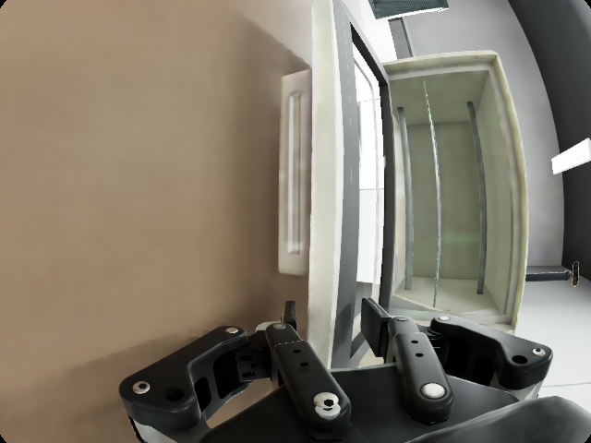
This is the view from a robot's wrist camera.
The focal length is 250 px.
<question>Align with pixel [460, 193]: left or right? Tell me briefly.</question>
<answer>To reach pixel [460, 193], the hand has to go right.</answer>
<question>Align with pixel [269, 74]: left or right? Tell me briefly.</question>
<answer>To reach pixel [269, 74], the hand has to go left.</answer>
<question>Align with pixel [500, 155]: left or right? Tell me briefly.</question>
<answer>To reach pixel [500, 155], the hand has to go right.</answer>
<question>Teleop check — nudging the hand 5 cm forward, would it still be short of pixel [269, 74]? (yes/no)</question>
<answer>No</answer>
